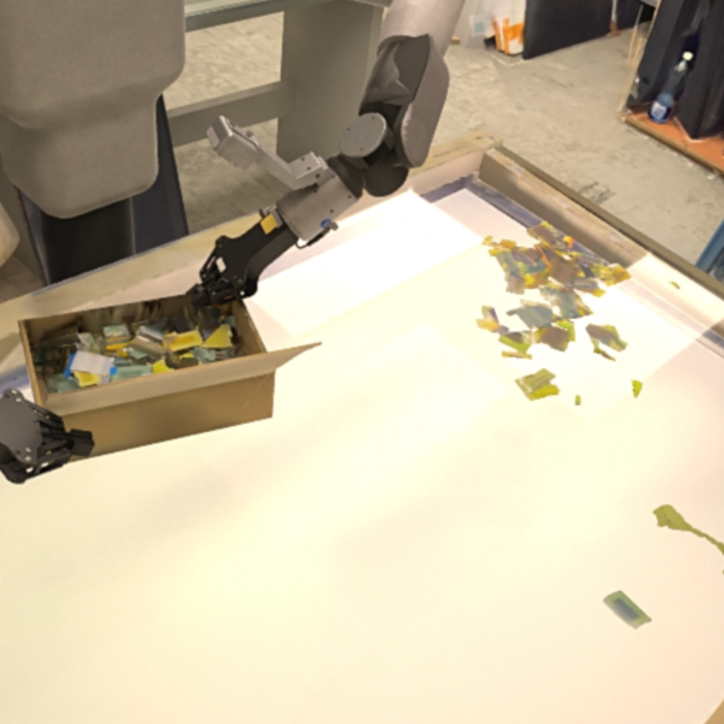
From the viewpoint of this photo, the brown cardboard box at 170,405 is 948 millimetres away.
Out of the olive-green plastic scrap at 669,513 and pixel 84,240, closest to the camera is the olive-green plastic scrap at 669,513.
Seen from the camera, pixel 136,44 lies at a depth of 1109 millimetres.
